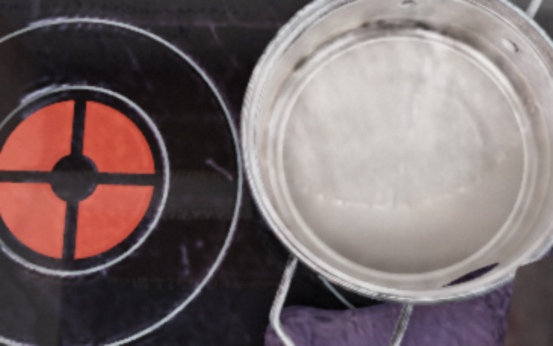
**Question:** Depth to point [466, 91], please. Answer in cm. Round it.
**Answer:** 34 cm or so.

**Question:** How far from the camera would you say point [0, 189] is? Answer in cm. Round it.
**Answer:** Roughly 34 cm from the viewpoint.

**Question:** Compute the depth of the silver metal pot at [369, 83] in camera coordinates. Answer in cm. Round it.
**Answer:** Close to 34 cm.

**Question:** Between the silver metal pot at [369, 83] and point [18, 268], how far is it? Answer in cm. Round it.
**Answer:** Just about 12 cm.

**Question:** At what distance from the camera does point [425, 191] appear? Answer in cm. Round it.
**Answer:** Around 33 cm.

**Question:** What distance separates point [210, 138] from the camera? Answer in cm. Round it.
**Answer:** I'd estimate 34 cm.

